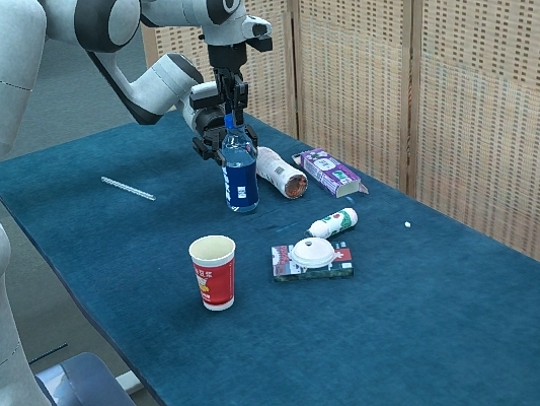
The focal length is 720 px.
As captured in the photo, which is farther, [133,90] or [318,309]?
[133,90]

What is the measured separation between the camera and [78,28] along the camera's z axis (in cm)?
87.1

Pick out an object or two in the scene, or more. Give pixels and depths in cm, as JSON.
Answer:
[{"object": "white bottle", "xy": [267, 162], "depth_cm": 164.3}, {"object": "blue bottle", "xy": [240, 167], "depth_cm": 148.7}, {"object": "red paper cup", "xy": [217, 284], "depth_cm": 123.0}, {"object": "straw", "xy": [123, 186], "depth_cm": 168.9}, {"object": "purple box", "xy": [331, 171], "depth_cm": 163.5}, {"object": "flat box", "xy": [284, 271], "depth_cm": 132.9}]

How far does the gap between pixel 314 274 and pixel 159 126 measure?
871 millimetres

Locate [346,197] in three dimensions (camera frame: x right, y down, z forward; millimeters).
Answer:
(170, -12, 1592)

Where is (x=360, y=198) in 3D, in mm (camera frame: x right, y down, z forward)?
(198, -10, 1584)

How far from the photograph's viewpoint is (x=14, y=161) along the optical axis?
6.146ft

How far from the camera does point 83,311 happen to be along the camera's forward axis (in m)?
1.31

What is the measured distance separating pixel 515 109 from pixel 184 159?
80.5cm

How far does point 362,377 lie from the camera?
1097 millimetres

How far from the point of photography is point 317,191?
162.5cm

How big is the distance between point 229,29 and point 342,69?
87.1cm

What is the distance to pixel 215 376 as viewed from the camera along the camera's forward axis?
112.0cm

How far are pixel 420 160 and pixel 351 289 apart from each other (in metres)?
0.82

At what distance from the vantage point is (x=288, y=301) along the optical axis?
127.3cm

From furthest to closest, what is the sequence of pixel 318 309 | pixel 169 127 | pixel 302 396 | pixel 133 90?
1. pixel 169 127
2. pixel 133 90
3. pixel 318 309
4. pixel 302 396

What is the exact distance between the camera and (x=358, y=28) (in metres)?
2.05

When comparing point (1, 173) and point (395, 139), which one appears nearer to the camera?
point (1, 173)
